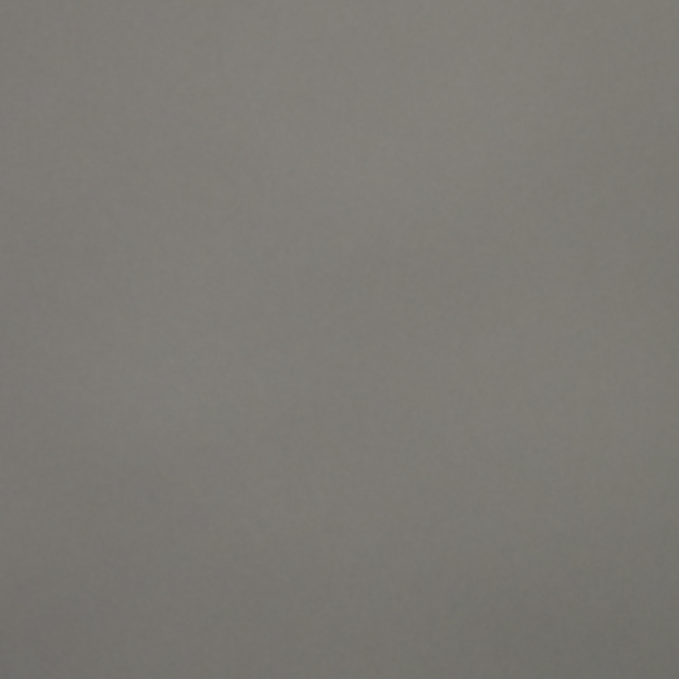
Please tell me whether point (152, 47) or point (183, 447) is farther from the camera. Answer: Point (183, 447)
Guess how far point (226, 437) is from the lens. Answer: Roughly 86 cm
is point (191, 489) closer than 50 cm to the camera Answer: No
How far back from the lens is point (591, 516)? Answer: Roughly 95 cm
Could you work out the distance between point (591, 516) and point (191, 489)? Answer: Roughly 29 cm
